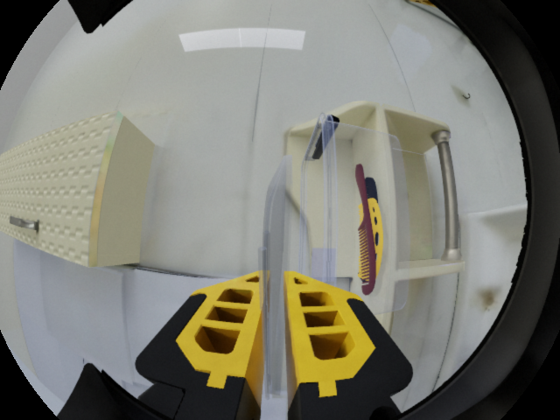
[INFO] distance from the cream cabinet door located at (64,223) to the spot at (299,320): 29.2 centimetres
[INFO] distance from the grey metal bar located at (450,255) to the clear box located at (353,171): 18.8 centimetres
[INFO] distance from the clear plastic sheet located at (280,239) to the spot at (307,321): 3.0 centimetres
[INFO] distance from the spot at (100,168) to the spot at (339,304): 26.2 centimetres
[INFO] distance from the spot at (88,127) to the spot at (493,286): 69.7 centimetres
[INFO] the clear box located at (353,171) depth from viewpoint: 14.7 centimetres
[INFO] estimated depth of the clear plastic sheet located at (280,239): 5.4 centimetres
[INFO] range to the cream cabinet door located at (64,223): 16.0 centimetres
